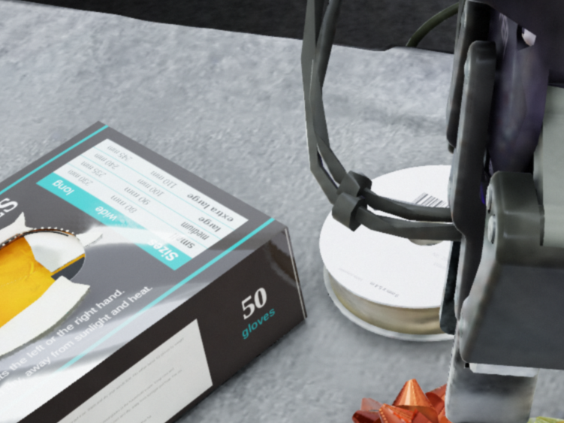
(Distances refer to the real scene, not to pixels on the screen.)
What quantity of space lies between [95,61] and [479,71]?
0.53 metres

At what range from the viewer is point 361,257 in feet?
2.02

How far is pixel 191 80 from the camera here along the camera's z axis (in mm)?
777

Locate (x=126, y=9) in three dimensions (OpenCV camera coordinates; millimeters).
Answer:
(-257, -334, 2269)

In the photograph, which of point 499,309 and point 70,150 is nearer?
point 499,309

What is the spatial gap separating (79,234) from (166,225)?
0.122 feet

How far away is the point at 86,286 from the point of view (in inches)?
22.02

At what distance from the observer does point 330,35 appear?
343mm

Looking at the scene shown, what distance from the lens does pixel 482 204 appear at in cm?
31.1

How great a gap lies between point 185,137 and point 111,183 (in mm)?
126

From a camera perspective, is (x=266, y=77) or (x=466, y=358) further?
(x=266, y=77)

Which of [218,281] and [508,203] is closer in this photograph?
[508,203]

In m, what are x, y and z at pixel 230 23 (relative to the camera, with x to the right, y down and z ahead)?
(-0.082, -0.301, 2.194)

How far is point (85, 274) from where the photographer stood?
567 millimetres

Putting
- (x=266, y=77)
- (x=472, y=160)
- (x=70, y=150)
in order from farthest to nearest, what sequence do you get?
1. (x=266, y=77)
2. (x=70, y=150)
3. (x=472, y=160)

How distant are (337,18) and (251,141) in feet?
1.26

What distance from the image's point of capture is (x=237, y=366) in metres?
0.59

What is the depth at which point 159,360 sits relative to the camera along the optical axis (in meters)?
0.56

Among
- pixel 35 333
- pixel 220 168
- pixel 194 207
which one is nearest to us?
pixel 35 333

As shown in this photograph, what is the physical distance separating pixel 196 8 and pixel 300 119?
5.052 ft

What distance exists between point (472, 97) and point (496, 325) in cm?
5.0

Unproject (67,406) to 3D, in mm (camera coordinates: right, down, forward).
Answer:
(-82, 75, 527)

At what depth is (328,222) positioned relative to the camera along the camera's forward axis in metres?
0.64
